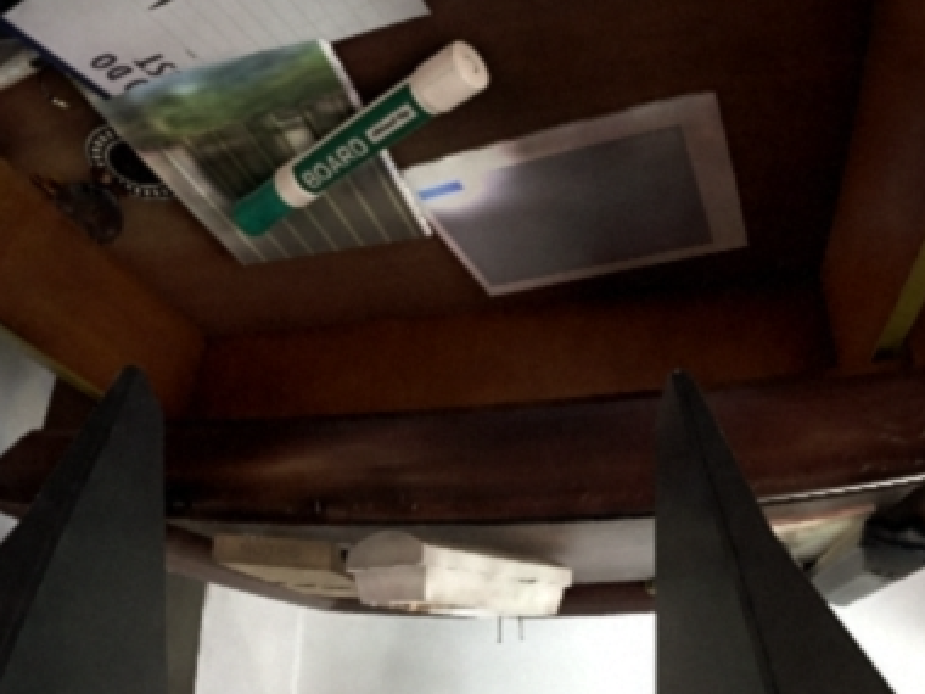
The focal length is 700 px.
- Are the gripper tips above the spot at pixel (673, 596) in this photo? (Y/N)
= Y
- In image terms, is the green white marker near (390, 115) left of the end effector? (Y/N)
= Y
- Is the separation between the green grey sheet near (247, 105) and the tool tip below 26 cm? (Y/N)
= Y
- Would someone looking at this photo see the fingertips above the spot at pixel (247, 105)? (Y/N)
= N
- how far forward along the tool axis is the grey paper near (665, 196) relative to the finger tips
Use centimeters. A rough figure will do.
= 17
